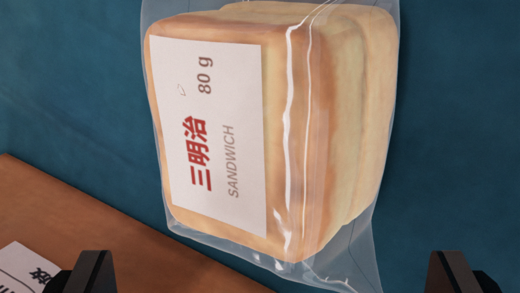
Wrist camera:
(1) Approach-axis distance from fingertips to the spot at pixel [150, 215], please. (in metres) Reply in plain English.
Solution: Close to 0.13 meters.
(2) Which one's closer to the fingers, the spot at pixel [15, 184] or the spot at pixel [461, 204]? Reply in plain English.
Solution: the spot at pixel [461, 204]
(3) The spot at pixel [150, 215] is on the left or the right of the end effector? Reply in plain English.
Solution: It's left for the spot at pixel [150, 215].
